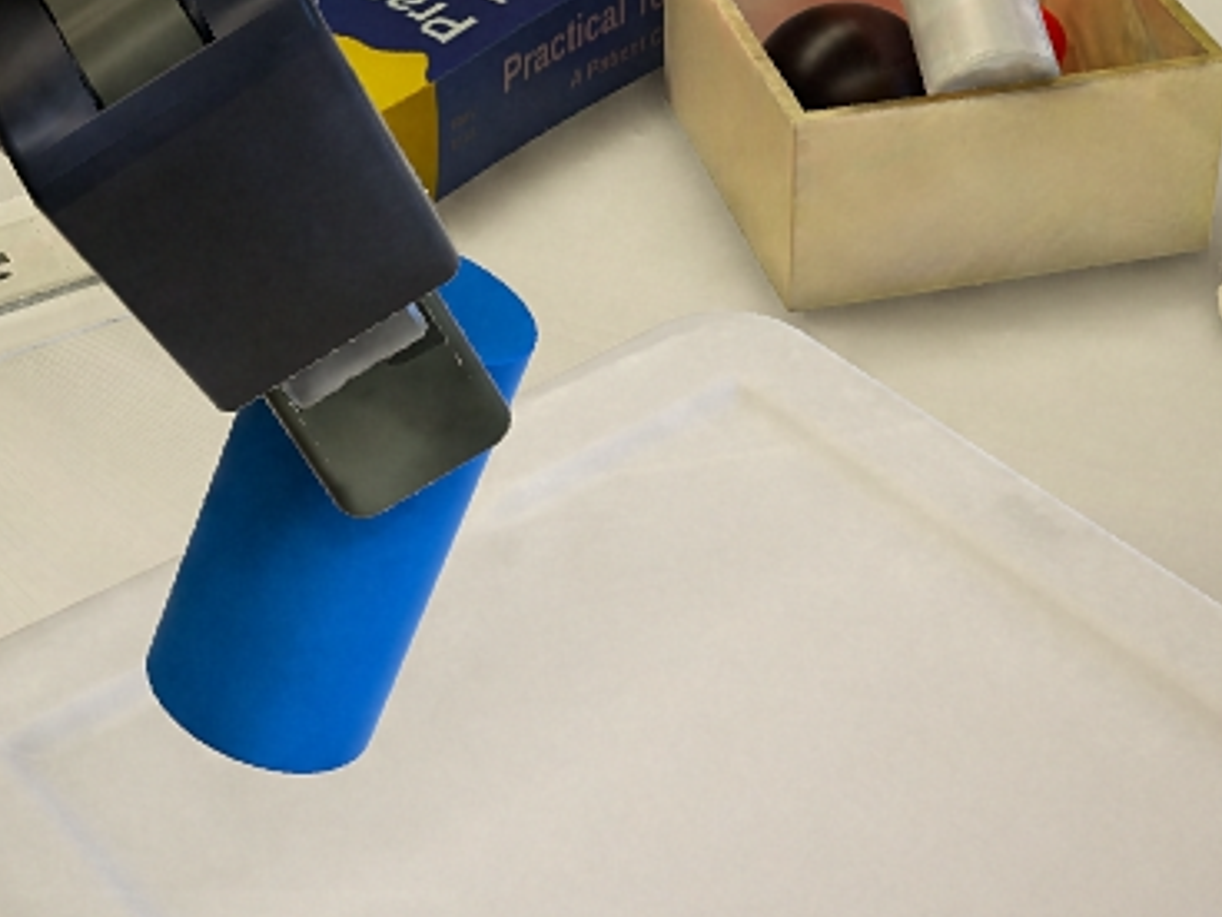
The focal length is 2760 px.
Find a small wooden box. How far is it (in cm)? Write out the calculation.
Position in the image: (805, 194)
Endpoints: (678, 122), (1218, 44)
Size in the image = sqrt((1218 - 678)**2 + (122 - 44)**2) = 546 px
True size ~ 15.7 cm
Distance = focal length * true size / size in the image = 2760 * 15.7 / 546 = 79.4 cm
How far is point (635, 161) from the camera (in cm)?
82.9
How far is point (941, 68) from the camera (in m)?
0.735
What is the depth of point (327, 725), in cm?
32.6
